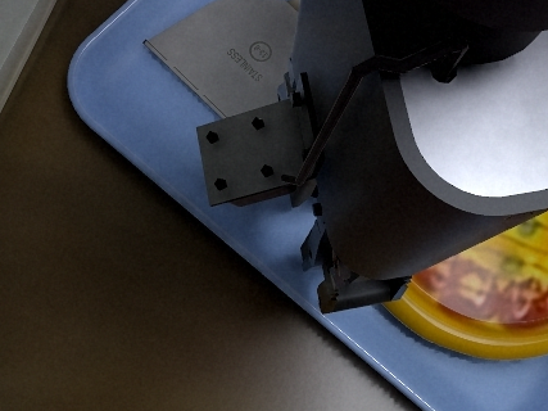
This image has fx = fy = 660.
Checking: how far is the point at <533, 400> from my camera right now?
Around 0.337 metres.

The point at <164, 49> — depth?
Around 0.367 metres.

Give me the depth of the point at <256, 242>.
Around 0.341 metres.

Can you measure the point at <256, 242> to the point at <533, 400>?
Around 0.166 metres.

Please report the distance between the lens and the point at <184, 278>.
Around 0.341 metres.

